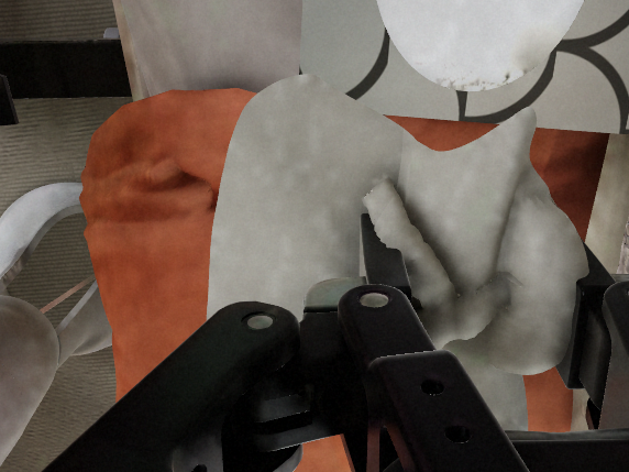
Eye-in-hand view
Q: Depth to the spot at (382, 2), please. Give it in meters.
A: 0.244
Q: Say which is more distant from the camera: the spot at (604, 131) or the spot at (139, 370).
A: spot at (139, 370)
Q: Out of the spot at (628, 299) and the spot at (3, 348), which is closer in?
A: spot at (628, 299)
Q: Depth reading at the spot at (173, 105) in meters?
A: 0.387
